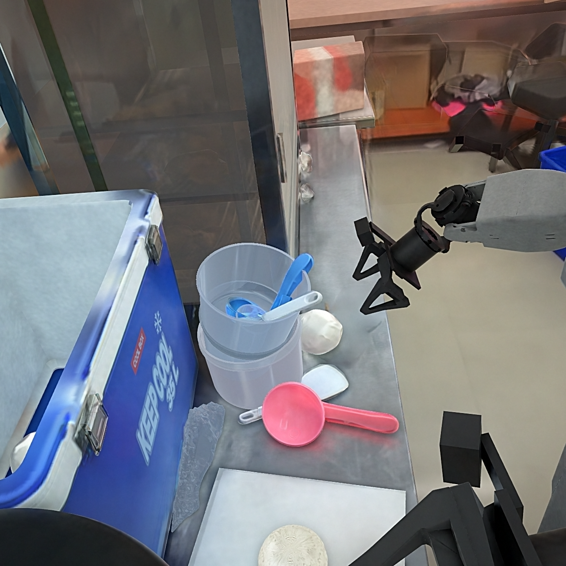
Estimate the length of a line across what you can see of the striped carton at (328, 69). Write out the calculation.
True size ~ 21.5 cm
Edge pixels: (325, 46), (335, 113)
Apparent size = sqrt((335 - 325)**2 + (113 - 46)**2) = 68 px
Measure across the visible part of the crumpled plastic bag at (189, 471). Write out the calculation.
True size ~ 20.4 cm
Edge pixels: (171, 531), (211, 401)
Apparent size = sqrt((211 - 171)**2 + (531 - 401)**2) = 136 px
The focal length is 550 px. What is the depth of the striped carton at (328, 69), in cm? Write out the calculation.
Distance = focal length * true size / apparent size = 550 * 21.5 / 68 = 173.9 cm
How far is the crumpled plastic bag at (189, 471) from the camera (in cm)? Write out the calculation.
Distance = focal length * true size / apparent size = 550 * 20.4 / 136 = 82.5 cm
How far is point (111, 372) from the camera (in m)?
0.581
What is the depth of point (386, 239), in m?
0.886
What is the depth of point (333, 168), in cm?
154.5
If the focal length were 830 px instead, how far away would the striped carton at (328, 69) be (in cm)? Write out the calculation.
Distance = focal length * true size / apparent size = 830 * 21.5 / 68 = 262.4 cm
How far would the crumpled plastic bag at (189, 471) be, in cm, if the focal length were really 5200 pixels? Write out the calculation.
Distance = focal length * true size / apparent size = 5200 * 20.4 / 136 = 780.0 cm
